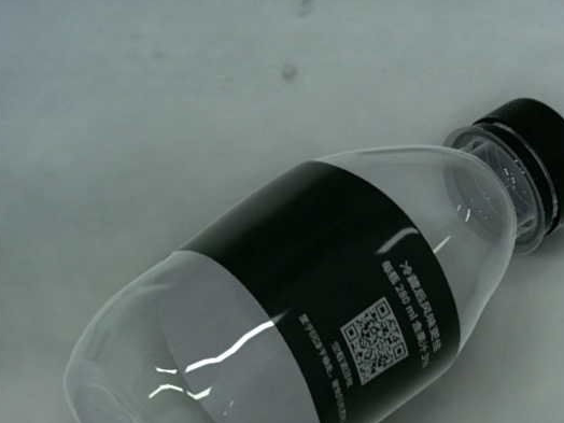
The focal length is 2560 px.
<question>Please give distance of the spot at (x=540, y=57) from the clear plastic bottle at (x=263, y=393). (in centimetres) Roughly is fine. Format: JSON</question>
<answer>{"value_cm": 15}</answer>
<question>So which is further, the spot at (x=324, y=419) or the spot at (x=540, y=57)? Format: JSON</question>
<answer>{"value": "spot at (x=540, y=57)"}</answer>
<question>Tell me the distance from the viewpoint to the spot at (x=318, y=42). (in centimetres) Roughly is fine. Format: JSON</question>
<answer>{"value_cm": 66}</answer>
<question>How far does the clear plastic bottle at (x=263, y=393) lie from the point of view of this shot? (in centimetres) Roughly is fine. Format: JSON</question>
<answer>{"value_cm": 55}</answer>
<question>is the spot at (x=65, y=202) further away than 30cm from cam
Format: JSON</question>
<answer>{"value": true}</answer>
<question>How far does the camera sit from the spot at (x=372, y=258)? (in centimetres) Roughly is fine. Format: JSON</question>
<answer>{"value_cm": 57}</answer>
